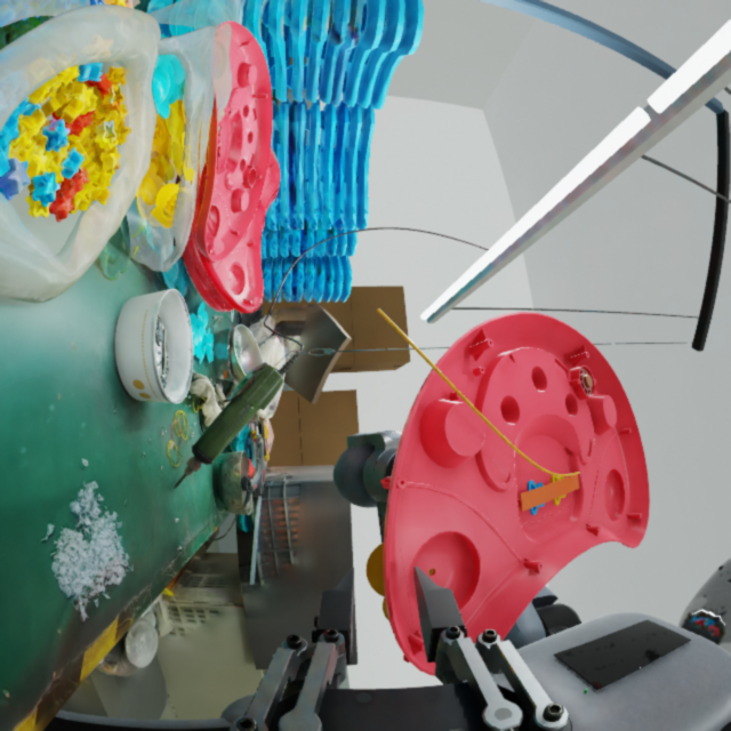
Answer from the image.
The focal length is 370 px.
the yellow plastic flower at x=169, y=191 or the red tray at x=489, y=487 farther away = yellow plastic flower
straight-line distance the green electric screwdriver at x=259, y=379 to the red tray at x=489, y=487 (metres) = 0.400
farther from viewpoint the spot at pixel x=197, y=687 vs the green electric screwdriver at x=259, y=379 = spot at pixel x=197, y=687
the spot at pixel x=539, y=667 or the spot at pixel x=258, y=337 in front = spot at pixel x=539, y=667
true distance the yellow plastic flower at x=169, y=191 to the spot at pixel x=197, y=687 (metres) = 1.298
the spot at pixel x=166, y=186 to the spot at pixel x=489, y=378 depth separation (metres) = 0.122
the spot at pixel x=152, y=496 depth from viewpoint (metres) = 0.417
